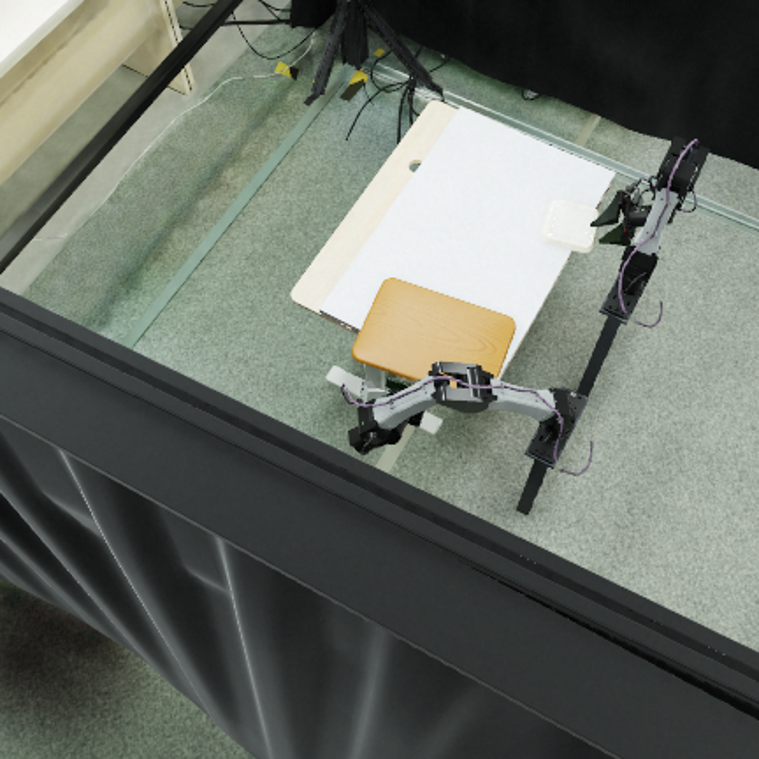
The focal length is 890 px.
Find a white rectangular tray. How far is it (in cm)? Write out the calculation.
Location: (561, 218)
Edge pixels: (544, 219), (597, 232)
Apparent span = sqrt((597 - 544)**2 + (232 - 219)**2) = 55 px
Actual span ~ 14.9 cm
Depth = focal length * actual span / apparent span = 890 * 14.9 / 55 = 241.1 cm
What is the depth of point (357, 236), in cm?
245.1
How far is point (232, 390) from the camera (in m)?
2.922
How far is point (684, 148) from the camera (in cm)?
212.2
